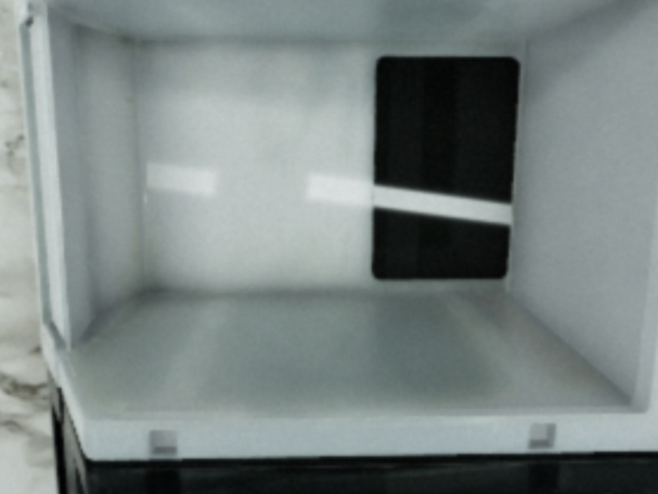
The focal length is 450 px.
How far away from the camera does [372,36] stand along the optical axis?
151 millimetres

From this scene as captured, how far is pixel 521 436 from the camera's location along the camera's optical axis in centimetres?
11.3

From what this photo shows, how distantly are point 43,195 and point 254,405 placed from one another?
93mm

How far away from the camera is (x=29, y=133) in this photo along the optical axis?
132 millimetres

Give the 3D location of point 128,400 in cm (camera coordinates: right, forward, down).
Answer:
(-5.0, 11.5, 3.6)

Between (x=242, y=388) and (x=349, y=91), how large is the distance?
0.355 ft

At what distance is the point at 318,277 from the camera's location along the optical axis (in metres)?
0.181

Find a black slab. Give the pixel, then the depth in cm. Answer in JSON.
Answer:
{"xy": [422, 143], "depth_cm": 16.6}

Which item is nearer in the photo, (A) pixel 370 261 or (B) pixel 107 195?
(B) pixel 107 195

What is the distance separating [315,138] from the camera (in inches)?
6.55

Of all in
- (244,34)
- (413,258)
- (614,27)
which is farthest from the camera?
(413,258)

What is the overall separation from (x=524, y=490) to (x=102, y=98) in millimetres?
167

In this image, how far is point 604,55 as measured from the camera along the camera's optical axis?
0.117 m

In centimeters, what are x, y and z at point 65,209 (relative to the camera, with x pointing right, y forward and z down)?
(-7.8, 12.8, -1.2)

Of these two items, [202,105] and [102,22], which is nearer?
[102,22]

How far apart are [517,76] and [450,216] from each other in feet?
0.190

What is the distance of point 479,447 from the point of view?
0.372 ft

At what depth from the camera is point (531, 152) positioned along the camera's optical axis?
160 mm
